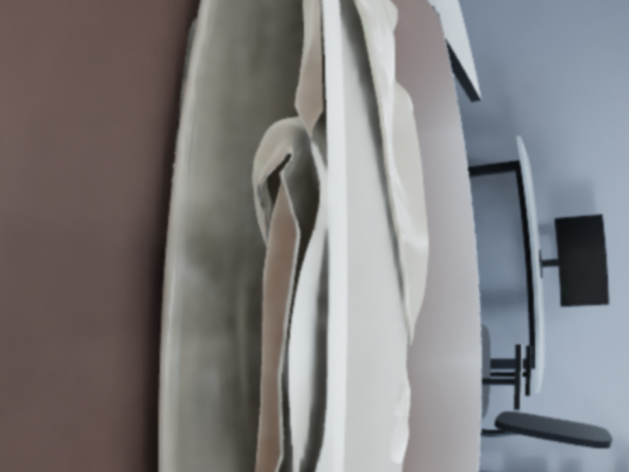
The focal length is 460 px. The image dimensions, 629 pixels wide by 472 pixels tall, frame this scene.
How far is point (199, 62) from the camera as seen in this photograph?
0.15m

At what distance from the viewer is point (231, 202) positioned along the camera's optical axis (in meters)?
0.17

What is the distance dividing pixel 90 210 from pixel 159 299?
0.04m

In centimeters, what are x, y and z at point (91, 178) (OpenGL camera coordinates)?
(-6.5, 1.9, -12.5)

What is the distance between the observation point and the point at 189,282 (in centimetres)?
13.9

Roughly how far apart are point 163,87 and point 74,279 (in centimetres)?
7.7

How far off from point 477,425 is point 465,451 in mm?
73

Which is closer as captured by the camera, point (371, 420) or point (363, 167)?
point (371, 420)

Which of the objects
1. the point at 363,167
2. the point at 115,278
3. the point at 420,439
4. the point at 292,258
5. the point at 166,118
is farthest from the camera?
the point at 420,439

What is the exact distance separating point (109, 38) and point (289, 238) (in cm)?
9.6

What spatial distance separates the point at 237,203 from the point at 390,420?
0.579ft

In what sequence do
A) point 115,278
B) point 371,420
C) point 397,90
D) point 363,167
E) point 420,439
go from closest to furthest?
point 115,278 < point 371,420 < point 363,167 < point 397,90 < point 420,439

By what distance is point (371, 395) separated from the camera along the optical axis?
239 millimetres

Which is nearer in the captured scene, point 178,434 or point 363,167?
point 178,434

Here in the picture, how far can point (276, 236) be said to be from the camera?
0.11m

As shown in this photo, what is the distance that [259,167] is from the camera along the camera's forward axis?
14.5 centimetres

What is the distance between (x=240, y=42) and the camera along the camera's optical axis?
0.18 meters

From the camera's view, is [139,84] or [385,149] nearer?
[139,84]

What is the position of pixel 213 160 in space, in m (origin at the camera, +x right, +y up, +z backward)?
(-0.036, 0.028, -0.160)

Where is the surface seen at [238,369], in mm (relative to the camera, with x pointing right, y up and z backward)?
(-25, -44, -147)

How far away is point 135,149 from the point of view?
0.14m

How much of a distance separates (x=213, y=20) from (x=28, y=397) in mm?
150

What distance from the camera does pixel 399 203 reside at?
301 millimetres
